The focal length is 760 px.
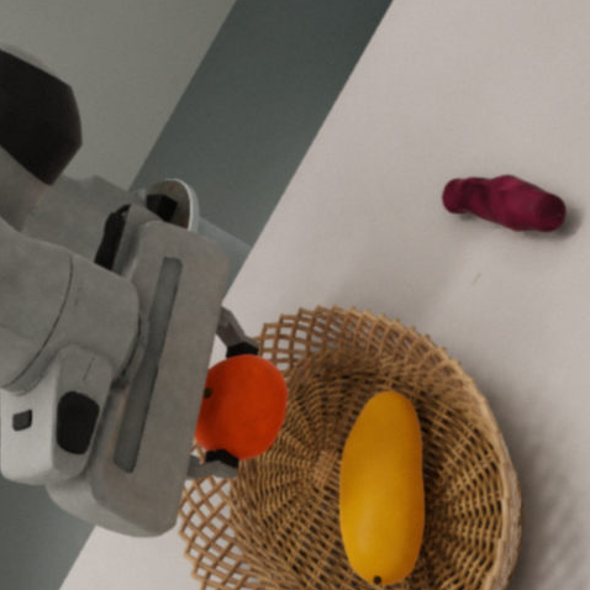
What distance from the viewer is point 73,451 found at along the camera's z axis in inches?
15.85

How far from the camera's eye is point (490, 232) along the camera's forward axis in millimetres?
557

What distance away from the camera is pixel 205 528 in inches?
25.62

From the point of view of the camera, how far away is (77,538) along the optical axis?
7.426 feet

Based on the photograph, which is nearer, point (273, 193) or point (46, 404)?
point (46, 404)

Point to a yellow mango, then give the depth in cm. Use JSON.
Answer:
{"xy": [382, 507], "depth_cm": 44.9}

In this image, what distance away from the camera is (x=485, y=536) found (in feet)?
1.471

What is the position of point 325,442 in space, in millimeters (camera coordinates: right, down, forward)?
(23, 112, 578)

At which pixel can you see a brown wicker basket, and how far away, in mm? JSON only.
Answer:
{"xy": [317, 463], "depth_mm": 569}

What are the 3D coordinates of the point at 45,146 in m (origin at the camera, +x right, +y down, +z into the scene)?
(-0.148, -0.088, 0.451)

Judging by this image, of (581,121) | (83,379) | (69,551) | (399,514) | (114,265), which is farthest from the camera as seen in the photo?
(69,551)

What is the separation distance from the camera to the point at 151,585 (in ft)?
2.205

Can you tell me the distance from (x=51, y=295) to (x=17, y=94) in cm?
12.1

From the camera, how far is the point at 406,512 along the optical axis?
0.449m

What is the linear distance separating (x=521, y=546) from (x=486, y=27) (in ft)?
1.441

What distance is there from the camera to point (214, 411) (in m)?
0.504

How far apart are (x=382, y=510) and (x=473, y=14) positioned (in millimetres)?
458

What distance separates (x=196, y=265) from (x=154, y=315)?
0.050m

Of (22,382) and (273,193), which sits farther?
(273,193)

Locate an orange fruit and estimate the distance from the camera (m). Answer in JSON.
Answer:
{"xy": [247, 414], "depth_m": 0.497}
